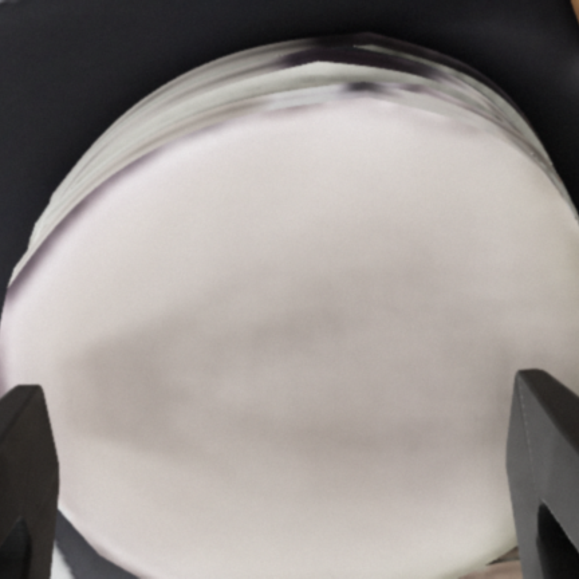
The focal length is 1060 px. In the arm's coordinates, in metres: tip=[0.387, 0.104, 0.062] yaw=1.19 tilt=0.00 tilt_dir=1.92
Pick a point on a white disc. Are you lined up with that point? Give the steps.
White disc: at (304, 73)
Where the gripper would land: (279, 389)
Error right in the picture: about 0.004 m
Error up in the picture: about 0.036 m
Picture right, in the arm's axes = (cos(yaw), sin(yaw)) = (cos(1.19), sin(1.19)) = (0.372, 0.928)
Picture up, in the arm's axes = (-sin(yaw), cos(yaw)) = (-0.928, 0.372)
Move = error right * picture right + error up * picture up = 0.004 * (0.372, 0.928) + 0.036 * (-0.928, 0.372) = (-0.032, 0.017) m
Target = tip + move = (0.387, 0.104) + (-0.032, 0.017) = (0.355, 0.121) m
Distance to move = sqrt((-0.032)^2 + 0.017^2) = 0.036 m
Lined up (within 0.02 m)? 0.036 >= 0.02, so no
